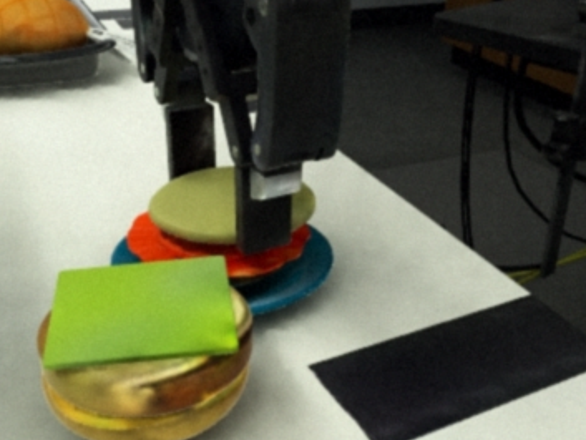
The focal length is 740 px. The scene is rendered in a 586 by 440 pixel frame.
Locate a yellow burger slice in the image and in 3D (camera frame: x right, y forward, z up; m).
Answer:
(62, 404), at (-0.069, 0.220, -0.055)

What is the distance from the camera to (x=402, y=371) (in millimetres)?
275

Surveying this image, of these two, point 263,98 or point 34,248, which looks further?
point 34,248

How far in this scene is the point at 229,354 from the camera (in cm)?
22.2

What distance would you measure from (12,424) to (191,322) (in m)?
0.075

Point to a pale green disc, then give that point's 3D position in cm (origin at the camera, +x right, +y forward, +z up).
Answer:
(186, 198), at (-4.6, 32.1, 0.9)

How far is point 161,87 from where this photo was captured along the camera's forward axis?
0.323 meters

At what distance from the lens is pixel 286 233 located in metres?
0.294

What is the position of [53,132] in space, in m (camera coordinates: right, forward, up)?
(-0.159, 0.495, 0.058)

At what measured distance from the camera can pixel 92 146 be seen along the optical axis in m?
0.472

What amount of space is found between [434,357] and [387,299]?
0.043 m

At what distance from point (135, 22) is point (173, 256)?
0.363 feet

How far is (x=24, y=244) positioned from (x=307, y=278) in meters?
0.143

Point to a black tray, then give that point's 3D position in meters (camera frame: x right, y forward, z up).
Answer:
(12, 67), at (-0.209, 0.557, 0.114)

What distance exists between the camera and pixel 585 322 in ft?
5.430

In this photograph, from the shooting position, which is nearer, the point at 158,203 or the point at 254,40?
the point at 254,40

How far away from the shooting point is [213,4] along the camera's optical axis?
263 mm

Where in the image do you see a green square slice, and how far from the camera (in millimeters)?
(85, 317), 231 millimeters

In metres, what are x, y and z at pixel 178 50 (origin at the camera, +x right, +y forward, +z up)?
(-0.047, 0.309, 0.070)

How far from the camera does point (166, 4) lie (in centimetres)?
28.6

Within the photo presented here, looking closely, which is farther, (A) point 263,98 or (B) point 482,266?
(B) point 482,266
